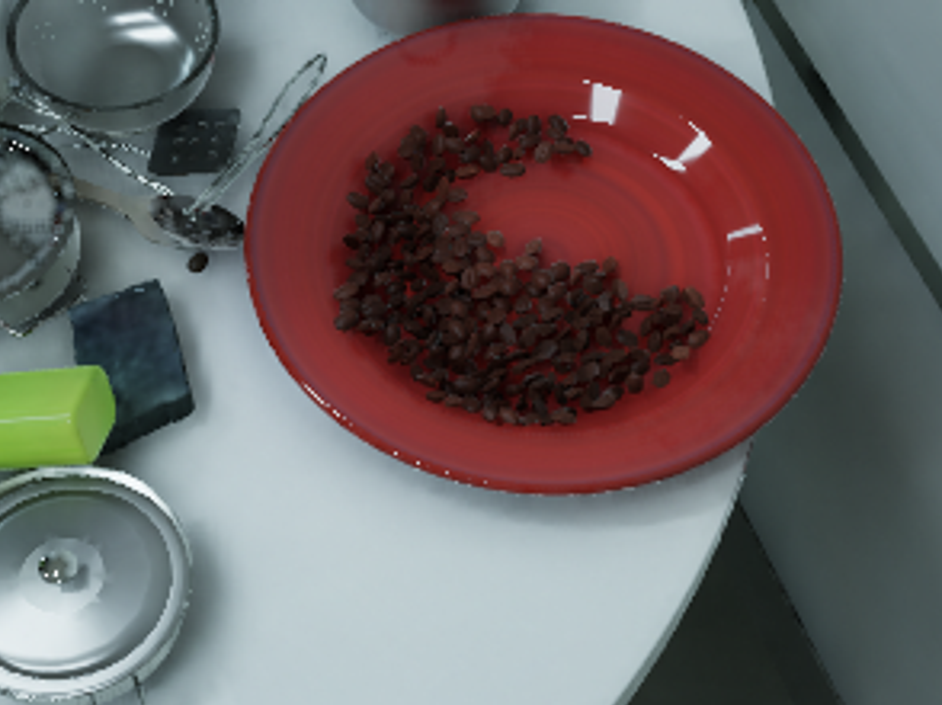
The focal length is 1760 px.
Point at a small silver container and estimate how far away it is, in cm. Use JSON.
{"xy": [165, 43], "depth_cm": 83.9}
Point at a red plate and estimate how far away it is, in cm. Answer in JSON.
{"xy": [684, 181], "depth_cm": 81.0}
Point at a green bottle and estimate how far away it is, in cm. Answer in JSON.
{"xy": [81, 418], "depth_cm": 68.9}
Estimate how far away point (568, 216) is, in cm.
79.8
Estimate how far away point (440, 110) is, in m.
0.81
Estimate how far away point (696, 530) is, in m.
0.72
